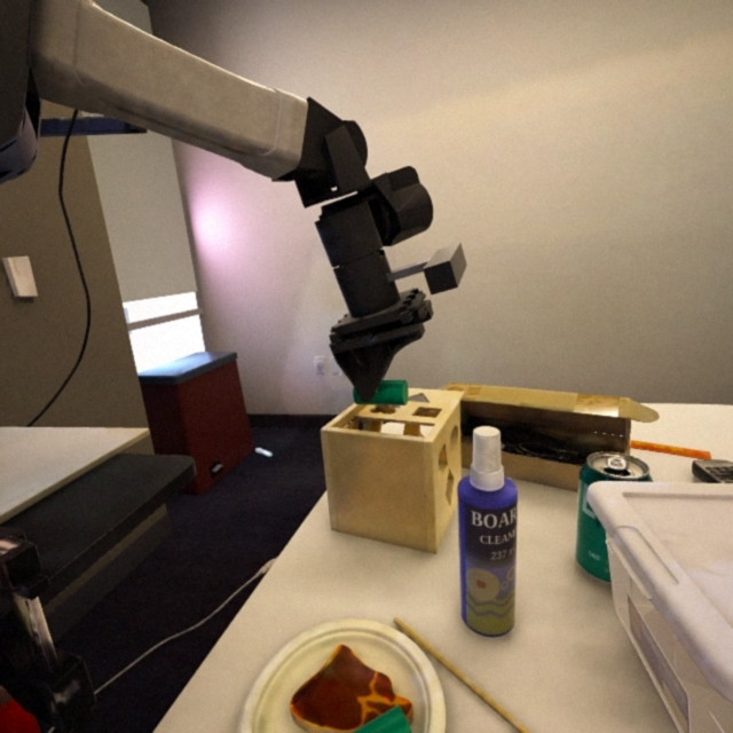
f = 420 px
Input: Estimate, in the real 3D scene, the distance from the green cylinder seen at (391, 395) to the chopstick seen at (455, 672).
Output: roughly 259 mm
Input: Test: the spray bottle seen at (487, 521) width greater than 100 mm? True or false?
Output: false
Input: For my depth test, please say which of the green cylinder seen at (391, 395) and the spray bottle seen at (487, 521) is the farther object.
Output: the green cylinder
